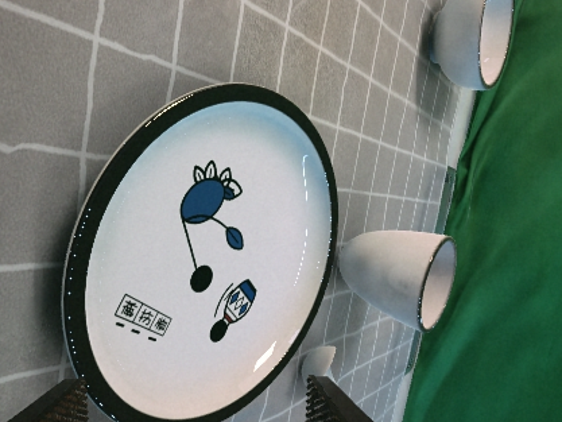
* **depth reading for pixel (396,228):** 41 centimeters
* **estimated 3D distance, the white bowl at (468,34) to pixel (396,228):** 19 centimeters
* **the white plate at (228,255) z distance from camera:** 20 centimeters
